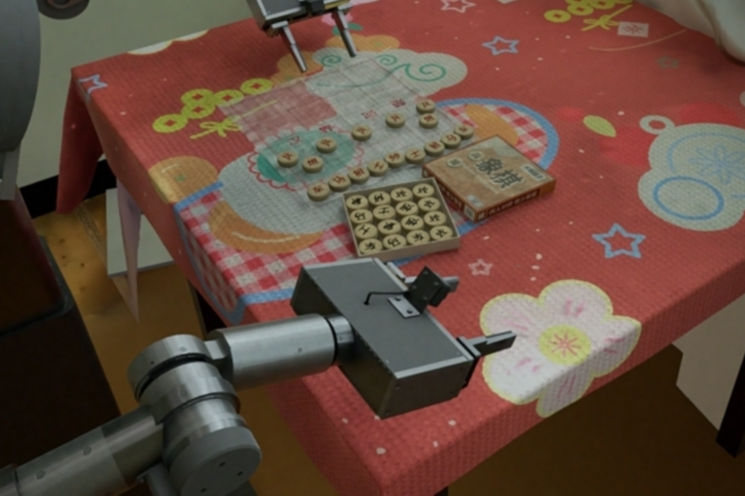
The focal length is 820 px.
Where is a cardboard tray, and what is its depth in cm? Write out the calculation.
Pixel: (443, 244)
Opposite edges: (350, 229), (448, 211)
Size in the image = sqrt((448 - 350)^2 + (229 - 211)^2) = 100 px
Actual size: about 12.3 cm
Distance = focal length * actual size / size in the image = 820 * 12.3 / 100 = 100.9 cm
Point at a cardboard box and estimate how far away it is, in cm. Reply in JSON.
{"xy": [466, 174], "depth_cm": 106.2}
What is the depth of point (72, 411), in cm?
96.8
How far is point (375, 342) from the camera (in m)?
0.653
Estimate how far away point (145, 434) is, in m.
0.523
